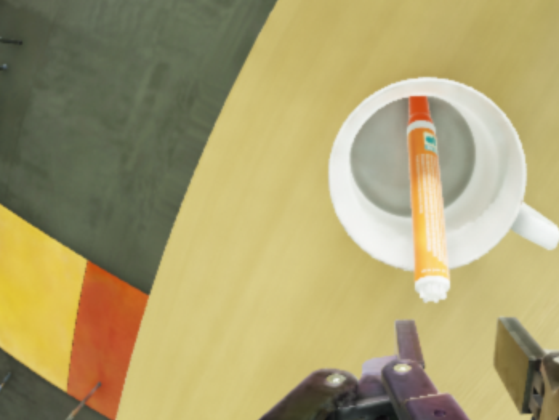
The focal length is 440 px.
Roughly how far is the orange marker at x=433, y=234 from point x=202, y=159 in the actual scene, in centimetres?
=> 17.7 centimetres
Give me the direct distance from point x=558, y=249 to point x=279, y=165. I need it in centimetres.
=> 21.1 centimetres
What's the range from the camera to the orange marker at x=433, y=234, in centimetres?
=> 19.4 centimetres
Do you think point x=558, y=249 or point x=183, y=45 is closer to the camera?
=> point x=558, y=249
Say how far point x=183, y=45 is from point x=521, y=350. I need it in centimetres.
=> 107.2 centimetres
